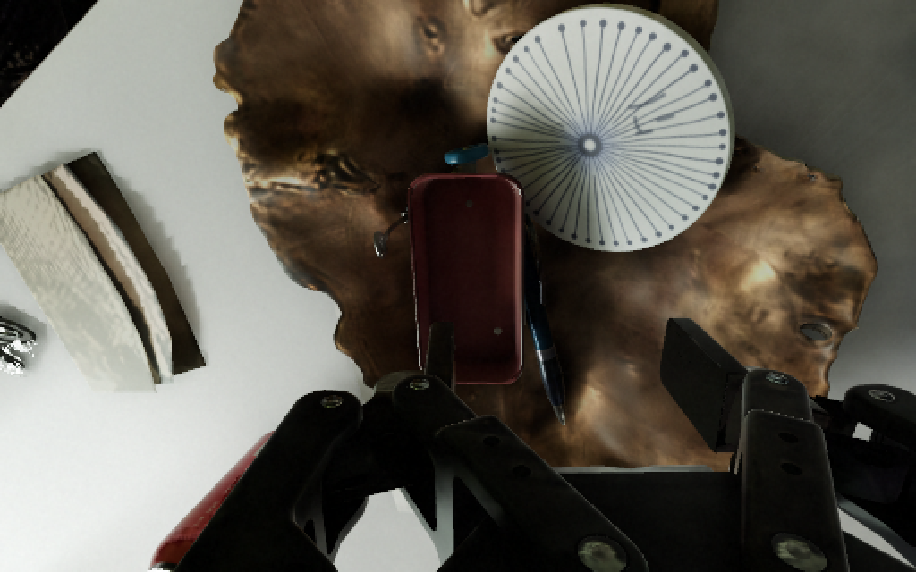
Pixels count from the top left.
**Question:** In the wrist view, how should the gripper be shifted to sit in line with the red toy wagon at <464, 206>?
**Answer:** 2.8 cm left, 2.5 cm up

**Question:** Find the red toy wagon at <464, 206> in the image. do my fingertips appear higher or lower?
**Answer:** lower

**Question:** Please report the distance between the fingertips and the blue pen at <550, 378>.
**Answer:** 12.1 cm

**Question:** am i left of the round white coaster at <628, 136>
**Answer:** yes

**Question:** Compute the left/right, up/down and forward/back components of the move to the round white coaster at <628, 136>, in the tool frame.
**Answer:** 3.7 cm right, 5.7 cm up, 6.5 cm forward

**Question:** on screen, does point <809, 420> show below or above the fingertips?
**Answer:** below

